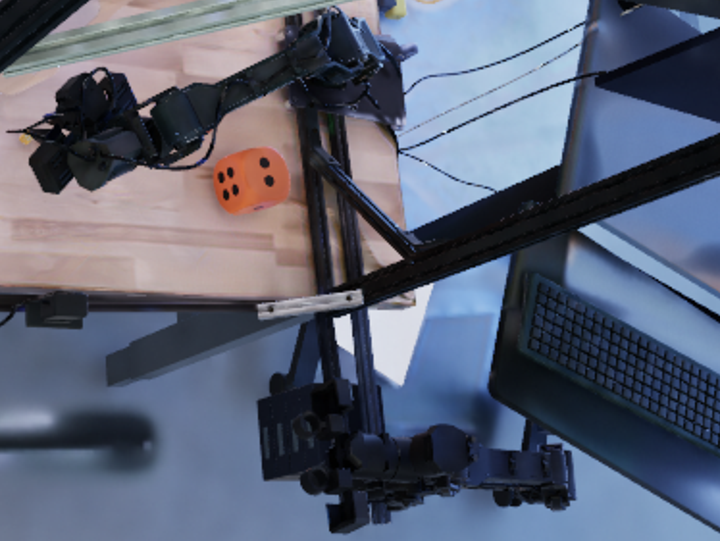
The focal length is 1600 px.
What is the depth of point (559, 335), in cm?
242.7
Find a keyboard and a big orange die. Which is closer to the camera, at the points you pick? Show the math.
Keyboard: at (603, 366), depth ≈ 245.5 cm
Big orange die: at (251, 178), depth ≈ 222.2 cm
Compare the depths: 222.2 < 245.5
Closer to the camera: big orange die
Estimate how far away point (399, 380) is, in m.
3.42
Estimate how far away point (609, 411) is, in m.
2.46
